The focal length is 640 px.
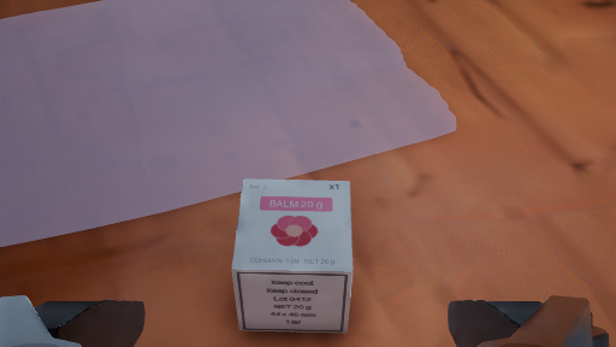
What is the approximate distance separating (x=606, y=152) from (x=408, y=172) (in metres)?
0.10

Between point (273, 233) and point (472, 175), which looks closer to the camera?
point (273, 233)

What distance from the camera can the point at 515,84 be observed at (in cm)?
37.0

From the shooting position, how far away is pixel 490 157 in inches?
12.90

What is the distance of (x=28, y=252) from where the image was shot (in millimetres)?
282

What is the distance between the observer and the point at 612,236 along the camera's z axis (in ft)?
0.96

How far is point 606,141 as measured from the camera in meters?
0.34

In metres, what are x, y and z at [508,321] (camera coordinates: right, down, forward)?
(0.037, 0.027, 0.120)

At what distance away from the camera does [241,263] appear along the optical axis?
0.749 ft

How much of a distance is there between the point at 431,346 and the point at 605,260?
9.2 cm

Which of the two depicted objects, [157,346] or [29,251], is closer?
[157,346]

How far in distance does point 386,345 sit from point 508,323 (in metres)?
0.14

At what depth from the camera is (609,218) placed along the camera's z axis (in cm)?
29.9

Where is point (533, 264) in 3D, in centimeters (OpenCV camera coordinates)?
(9.8, 4.0, 28.0)

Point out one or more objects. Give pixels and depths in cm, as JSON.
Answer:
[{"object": "small white box", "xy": [272, 248], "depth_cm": 23.3}]

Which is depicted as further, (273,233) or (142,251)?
(142,251)

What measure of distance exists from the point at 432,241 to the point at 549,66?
15.9 cm

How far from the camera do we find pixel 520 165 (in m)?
0.32
